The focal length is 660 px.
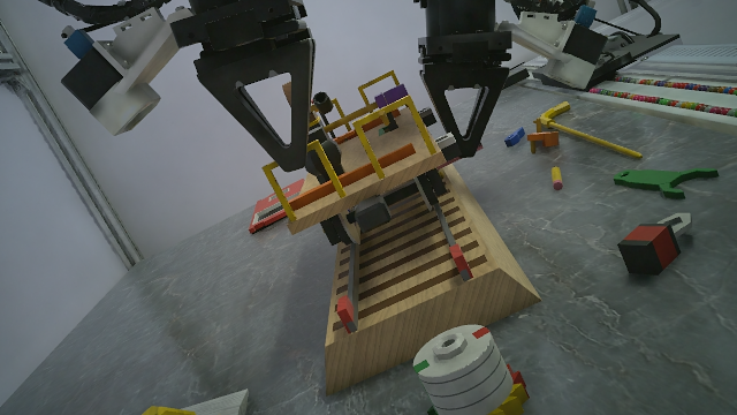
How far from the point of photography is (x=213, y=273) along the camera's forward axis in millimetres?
798

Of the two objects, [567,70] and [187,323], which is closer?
[567,70]

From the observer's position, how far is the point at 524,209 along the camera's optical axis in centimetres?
51.0

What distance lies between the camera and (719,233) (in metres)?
0.348

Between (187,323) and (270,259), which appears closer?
(187,323)

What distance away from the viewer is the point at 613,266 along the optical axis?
1.203 feet

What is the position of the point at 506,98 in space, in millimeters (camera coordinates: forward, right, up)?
(961, 201, 159)

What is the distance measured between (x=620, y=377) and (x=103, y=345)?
609 mm

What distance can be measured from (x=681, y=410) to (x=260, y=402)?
0.838ft

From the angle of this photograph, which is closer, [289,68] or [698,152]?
[289,68]

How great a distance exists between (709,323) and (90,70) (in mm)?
354

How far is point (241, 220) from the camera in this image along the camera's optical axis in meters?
1.050

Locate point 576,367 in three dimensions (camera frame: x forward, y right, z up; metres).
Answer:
(0.300, 0.094, -0.072)

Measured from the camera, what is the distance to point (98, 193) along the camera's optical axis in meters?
1.169

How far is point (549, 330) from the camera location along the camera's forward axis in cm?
33.8

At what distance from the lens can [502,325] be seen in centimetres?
36.4

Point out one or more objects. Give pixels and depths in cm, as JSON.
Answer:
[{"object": "light grey cylinder", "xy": [442, 369], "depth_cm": 28.4}, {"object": "lantern", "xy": [661, 246], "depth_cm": 33.9}, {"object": "yellow bent rod", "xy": [552, 123], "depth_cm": 67.6}, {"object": "green forked bar", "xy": [627, 178], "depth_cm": 46.0}, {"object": "wall", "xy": [263, 209], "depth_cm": 98.6}]

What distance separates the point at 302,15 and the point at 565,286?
9.42 inches
